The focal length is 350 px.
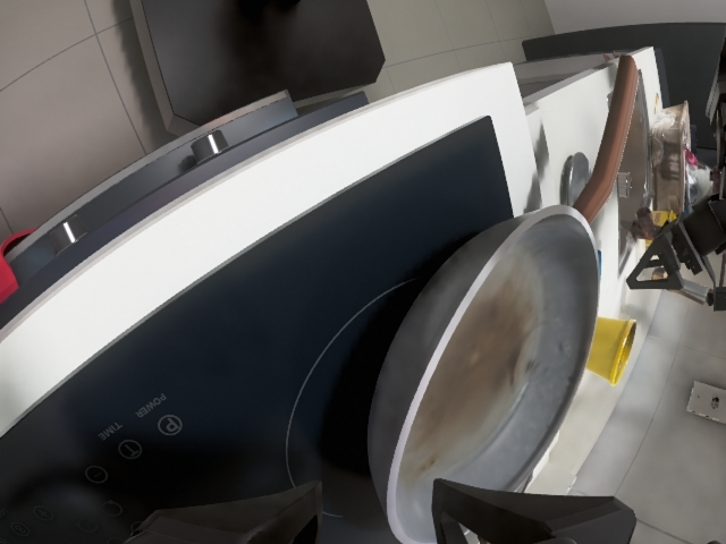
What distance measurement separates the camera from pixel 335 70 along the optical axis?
31.86 inches

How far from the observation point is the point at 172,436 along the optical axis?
0.13 meters

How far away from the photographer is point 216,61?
63.8 centimetres

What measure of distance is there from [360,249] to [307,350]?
5.3cm

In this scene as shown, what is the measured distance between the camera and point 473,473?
26.4 cm

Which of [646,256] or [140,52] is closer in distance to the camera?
[646,256]

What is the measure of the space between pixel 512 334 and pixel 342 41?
34.35 inches

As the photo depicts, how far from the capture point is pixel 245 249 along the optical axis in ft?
0.45

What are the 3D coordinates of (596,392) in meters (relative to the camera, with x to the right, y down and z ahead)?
(0.457, 0.237, 0.559)

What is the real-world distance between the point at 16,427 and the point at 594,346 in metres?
0.64

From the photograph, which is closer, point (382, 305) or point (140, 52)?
point (382, 305)

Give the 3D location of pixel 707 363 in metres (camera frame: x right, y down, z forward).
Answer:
(0.723, 0.192, 0.469)

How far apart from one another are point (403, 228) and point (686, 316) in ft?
2.83

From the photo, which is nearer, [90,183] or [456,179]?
[456,179]

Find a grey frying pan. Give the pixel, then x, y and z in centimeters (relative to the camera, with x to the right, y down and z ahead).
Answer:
(491, 411), at (10.9, 11.9, 26.9)

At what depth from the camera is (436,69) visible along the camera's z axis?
4.349 ft

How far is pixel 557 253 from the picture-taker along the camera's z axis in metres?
0.25

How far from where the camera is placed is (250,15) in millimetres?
647
